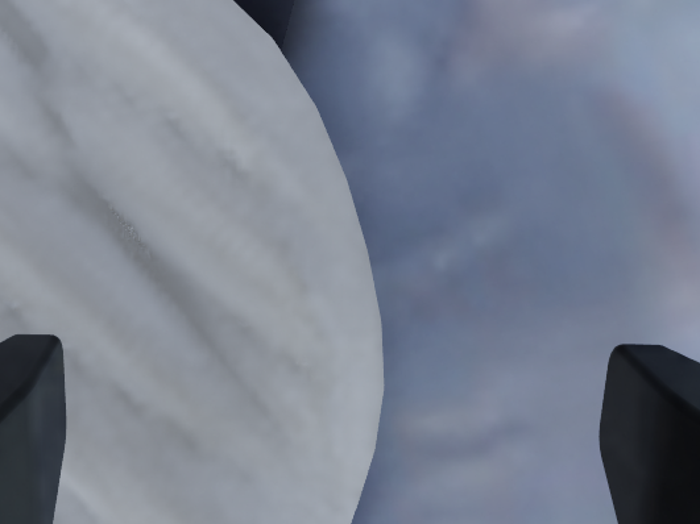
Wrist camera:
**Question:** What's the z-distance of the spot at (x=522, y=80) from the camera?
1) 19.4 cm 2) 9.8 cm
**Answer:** 1

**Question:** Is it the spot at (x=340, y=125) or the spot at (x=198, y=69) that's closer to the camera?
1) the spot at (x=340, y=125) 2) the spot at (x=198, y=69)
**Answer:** 2

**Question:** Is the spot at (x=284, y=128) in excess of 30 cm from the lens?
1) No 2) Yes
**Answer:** 1

